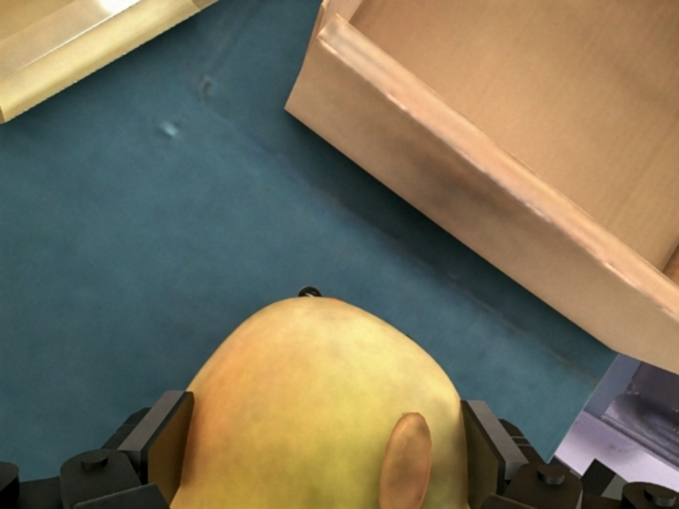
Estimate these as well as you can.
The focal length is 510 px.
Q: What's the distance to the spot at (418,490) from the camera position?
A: About 11.3 cm
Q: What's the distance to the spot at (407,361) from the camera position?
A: About 13.5 cm
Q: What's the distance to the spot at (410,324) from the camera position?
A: About 29.3 cm
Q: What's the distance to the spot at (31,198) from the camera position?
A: About 24.7 cm
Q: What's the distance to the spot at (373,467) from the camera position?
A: About 11.5 cm
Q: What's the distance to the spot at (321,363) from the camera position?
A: About 12.7 cm
